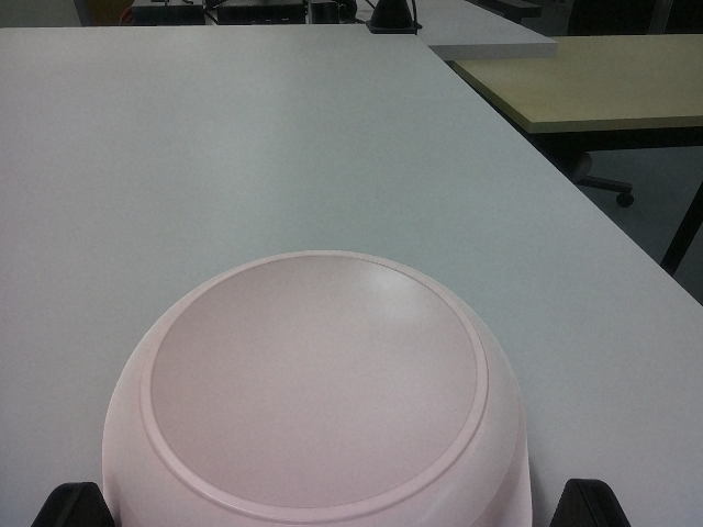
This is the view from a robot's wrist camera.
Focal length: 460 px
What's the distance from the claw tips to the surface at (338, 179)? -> 20.5 centimeters
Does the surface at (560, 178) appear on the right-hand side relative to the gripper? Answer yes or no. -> yes
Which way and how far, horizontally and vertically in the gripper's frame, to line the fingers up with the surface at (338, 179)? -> left 0.4 centimeters; down 1.5 centimeters
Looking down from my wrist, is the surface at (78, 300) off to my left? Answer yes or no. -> yes
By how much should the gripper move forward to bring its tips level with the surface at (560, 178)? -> 20.8 centimeters
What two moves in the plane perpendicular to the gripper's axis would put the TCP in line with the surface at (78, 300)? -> left 11.1 centimeters; down 2.6 centimeters
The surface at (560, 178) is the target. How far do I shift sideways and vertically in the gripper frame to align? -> right 13.4 centimeters; down 1.6 centimeters
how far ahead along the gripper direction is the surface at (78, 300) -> 9.2 centimeters
